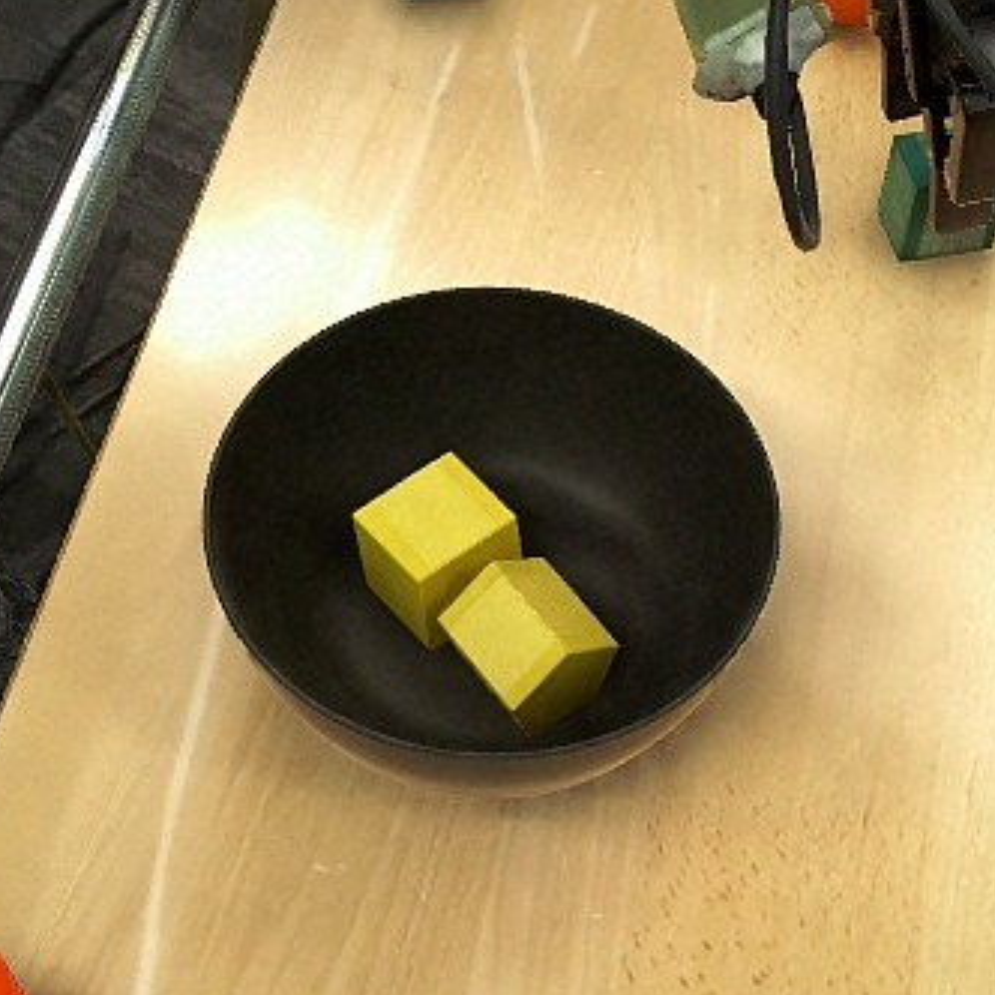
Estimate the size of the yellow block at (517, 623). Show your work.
Real span: about 5.2 cm
Edge pixels: (477, 575), (584, 704)
Span in pixels = sqrt((584 - 477)^2 + (704 - 575)^2) = 168 px
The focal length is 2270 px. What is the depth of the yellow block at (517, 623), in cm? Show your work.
Depth = focal length * real span / span in pixels = 2270 * 5.2 / 168 = 70.3 cm
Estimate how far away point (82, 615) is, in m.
0.712
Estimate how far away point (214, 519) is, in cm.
66.2
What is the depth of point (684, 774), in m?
0.698
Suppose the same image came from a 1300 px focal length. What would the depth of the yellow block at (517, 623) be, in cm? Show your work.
Depth = focal length * real span / span in pixels = 1300 * 5.2 / 168 = 40.2 cm
